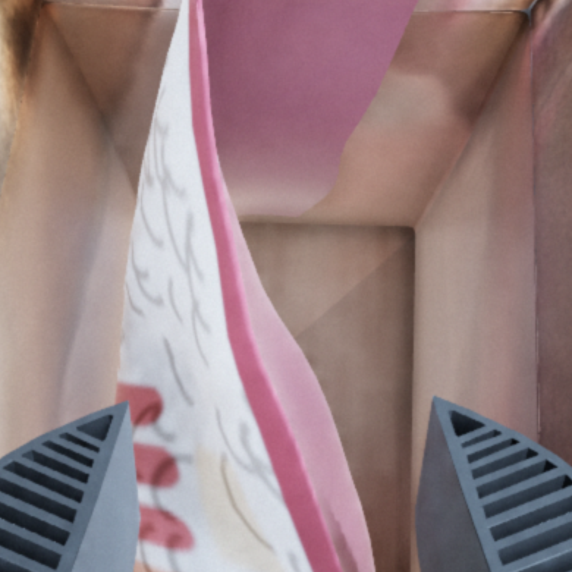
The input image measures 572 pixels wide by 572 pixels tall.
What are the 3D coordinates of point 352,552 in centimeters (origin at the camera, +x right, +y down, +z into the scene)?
(1.2, 4.6, 14.0)

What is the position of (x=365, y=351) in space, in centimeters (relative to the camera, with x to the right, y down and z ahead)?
(2.7, 2.2, 27.6)

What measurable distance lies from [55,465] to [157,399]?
6.1 cm

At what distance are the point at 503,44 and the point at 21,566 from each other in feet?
0.455

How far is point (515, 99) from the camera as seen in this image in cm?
16.7

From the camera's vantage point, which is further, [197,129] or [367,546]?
[367,546]

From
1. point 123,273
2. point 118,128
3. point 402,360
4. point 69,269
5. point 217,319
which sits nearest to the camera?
point 217,319

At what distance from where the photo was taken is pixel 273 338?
0.457ft

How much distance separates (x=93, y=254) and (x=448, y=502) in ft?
0.435

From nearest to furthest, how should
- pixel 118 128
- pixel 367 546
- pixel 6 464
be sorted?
pixel 6 464, pixel 367 546, pixel 118 128

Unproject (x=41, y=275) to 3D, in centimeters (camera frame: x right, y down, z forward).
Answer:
(-5.2, -0.2, 17.3)

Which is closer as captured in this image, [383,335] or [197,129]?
[197,129]

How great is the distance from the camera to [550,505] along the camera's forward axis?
3.75 inches

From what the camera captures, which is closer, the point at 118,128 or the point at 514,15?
the point at 514,15

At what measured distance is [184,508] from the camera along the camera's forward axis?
15.6 cm

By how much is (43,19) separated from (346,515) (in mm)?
112

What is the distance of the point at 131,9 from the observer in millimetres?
160

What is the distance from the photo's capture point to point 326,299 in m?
0.280

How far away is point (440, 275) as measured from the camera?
0.773ft

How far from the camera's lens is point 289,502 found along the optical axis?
130mm

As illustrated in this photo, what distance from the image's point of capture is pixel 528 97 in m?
0.157

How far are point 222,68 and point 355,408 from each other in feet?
0.483

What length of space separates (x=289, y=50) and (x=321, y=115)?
1.9 cm
